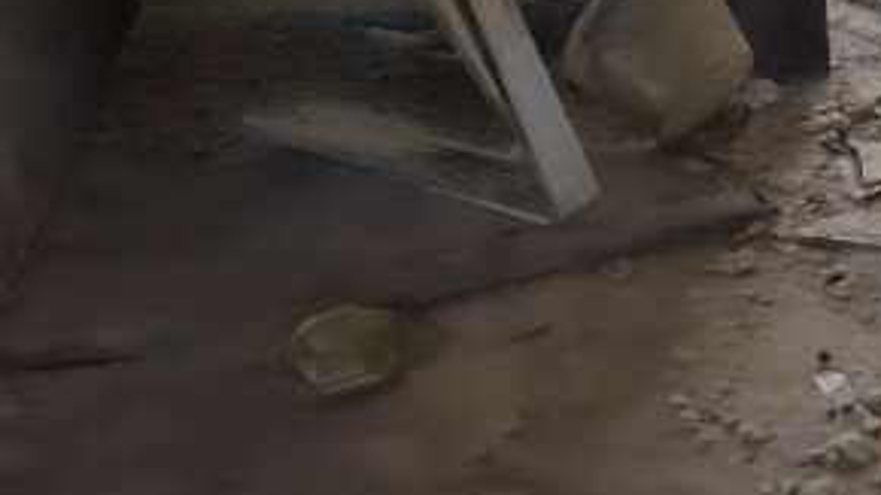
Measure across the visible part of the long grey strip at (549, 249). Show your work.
Actual span ~ 43.8 cm
Endpoints: (404, 284), (765, 199)
Span in the image = sqrt((765 - 404)**2 + (284 - 199)**2) = 371 px
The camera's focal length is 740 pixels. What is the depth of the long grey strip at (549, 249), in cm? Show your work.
Distance = focal length * actual span / span in the image = 740 * 43.8 / 371 = 87.4 cm
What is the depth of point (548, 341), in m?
0.799
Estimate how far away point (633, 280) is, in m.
0.837
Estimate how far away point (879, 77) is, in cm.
101.2
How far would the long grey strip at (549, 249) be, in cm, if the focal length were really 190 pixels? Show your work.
Distance = focal length * actual span / span in the image = 190 * 43.8 / 371 = 22.4 cm
